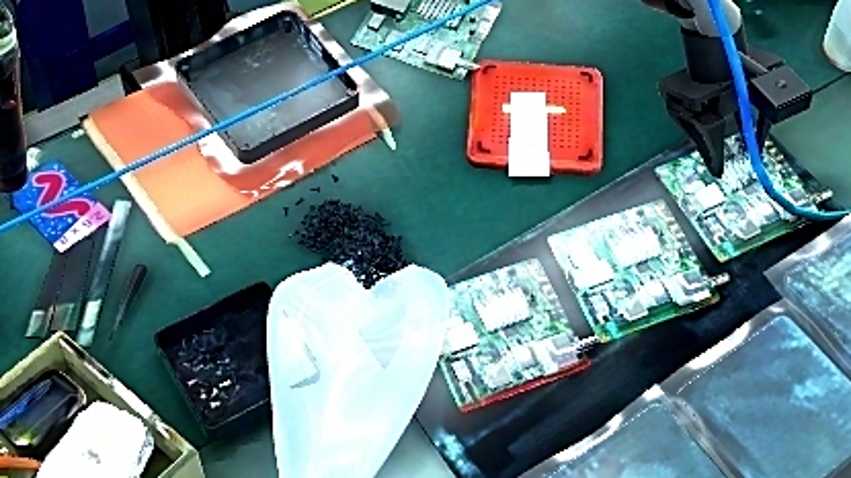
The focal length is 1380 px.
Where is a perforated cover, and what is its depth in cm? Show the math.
Location: (566, 115)
Endpoints: (469, 114), (602, 124)
Size in the image = sqrt((602 - 469)^2 + (124 - 114)^2) = 133 px
True size ≈ 12.8 cm
Distance = focal length * true size / size in the image = 1380 * 12.8 / 133 = 132.8 cm
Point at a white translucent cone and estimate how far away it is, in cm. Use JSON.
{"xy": [349, 399], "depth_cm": 107.0}
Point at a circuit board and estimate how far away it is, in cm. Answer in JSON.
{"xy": [626, 253], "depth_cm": 124.0}
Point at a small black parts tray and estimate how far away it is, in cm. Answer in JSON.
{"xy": [245, 306], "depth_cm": 119.1}
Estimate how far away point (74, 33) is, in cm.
204.5
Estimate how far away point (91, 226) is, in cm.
122.6
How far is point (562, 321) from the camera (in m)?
1.202
